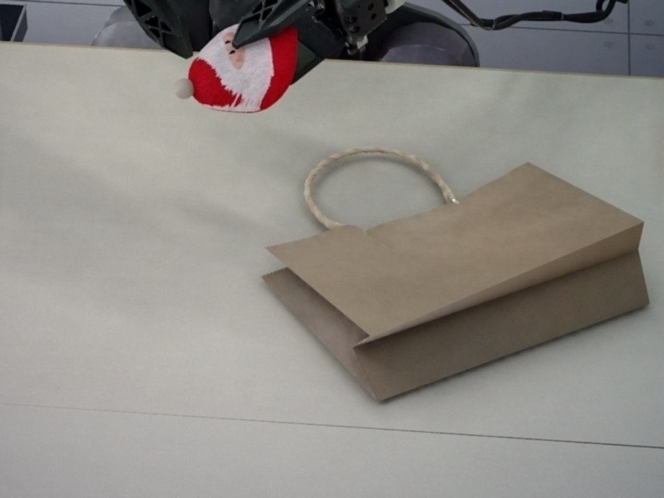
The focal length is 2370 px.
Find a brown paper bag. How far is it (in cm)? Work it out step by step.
Pixel: (543, 234)
Endpoints: (285, 303), (589, 193)
Size in pixels = sqrt((589 - 285)^2 + (303 - 193)^2) = 323 px
Actual size ≈ 22.1 cm
Depth = focal length * actual size / size in pixels = 2370 * 22.1 / 323 = 162.2 cm
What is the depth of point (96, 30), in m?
3.225
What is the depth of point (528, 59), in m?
3.177
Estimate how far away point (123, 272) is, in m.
1.624
